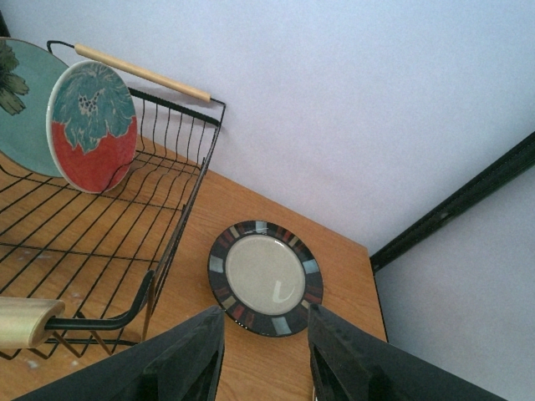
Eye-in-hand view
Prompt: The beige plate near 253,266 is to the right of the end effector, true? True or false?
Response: false

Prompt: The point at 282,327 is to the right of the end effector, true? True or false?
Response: true

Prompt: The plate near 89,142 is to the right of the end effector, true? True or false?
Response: false

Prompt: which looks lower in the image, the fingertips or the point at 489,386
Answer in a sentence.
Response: The point at 489,386 is lower in the image.

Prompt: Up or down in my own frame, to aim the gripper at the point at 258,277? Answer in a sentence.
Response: In the gripper frame, pointing straight at the point at 258,277 requires the gripper to move down.

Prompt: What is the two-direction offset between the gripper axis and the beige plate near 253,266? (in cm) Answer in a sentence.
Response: In the gripper frame, pointing the fingers straight at the beige plate near 253,266 calls for a shift of 2.6 cm left and 9.8 cm down.

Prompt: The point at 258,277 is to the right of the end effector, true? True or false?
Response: false

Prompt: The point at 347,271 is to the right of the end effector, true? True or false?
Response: true

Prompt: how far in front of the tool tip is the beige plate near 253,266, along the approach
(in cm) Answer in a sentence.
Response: The axial distance from the jaws to the beige plate near 253,266 is 27.0 cm.

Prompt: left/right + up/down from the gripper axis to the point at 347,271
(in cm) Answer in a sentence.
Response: The sideways and vertical offset from the gripper's axis to the point at 347,271 is 19.1 cm right and 14.7 cm down.

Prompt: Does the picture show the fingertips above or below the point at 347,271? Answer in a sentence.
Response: In the picture, the fingertips are below the point at 347,271.

